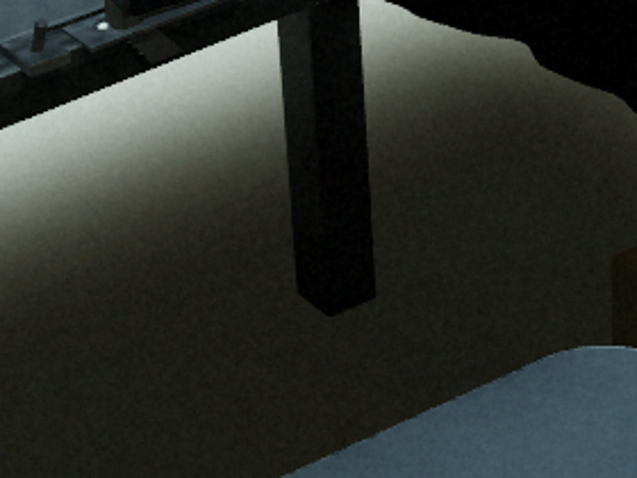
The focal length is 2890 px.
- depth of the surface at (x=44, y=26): 1.25 m
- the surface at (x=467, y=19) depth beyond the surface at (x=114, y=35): 1.03 m
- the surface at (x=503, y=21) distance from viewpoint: 2.29 m
